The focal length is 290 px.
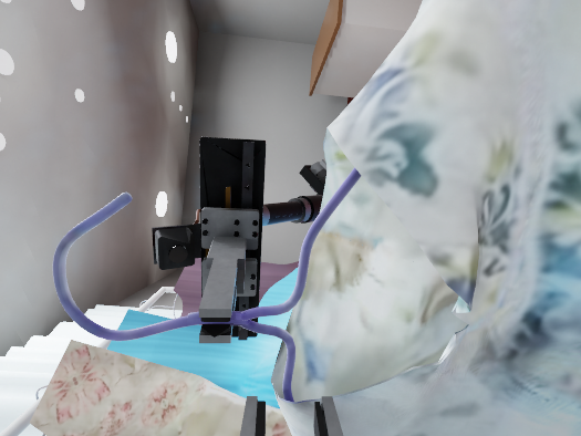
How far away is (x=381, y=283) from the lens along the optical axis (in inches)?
6.17

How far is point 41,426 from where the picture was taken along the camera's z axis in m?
0.397

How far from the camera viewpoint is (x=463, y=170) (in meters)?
0.096

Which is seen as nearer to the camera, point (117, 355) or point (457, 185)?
point (457, 185)

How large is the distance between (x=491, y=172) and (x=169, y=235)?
18.0 centimetres

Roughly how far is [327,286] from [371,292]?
26 millimetres

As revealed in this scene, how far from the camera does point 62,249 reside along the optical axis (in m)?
0.110

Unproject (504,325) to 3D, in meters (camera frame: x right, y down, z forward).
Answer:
(0.078, 0.039, 0.110)

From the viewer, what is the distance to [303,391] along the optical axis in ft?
0.501

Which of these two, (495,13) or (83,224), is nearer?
(495,13)

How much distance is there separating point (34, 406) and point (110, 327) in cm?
130.1

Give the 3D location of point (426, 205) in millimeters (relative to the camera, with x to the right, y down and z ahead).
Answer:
(46, -4, 100)

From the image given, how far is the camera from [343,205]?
0.170 meters

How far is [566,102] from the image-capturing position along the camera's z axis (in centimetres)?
9.1

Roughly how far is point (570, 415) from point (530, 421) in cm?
1.3

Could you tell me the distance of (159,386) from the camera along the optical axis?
1.246ft

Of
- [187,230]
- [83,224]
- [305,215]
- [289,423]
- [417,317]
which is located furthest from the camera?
[305,215]
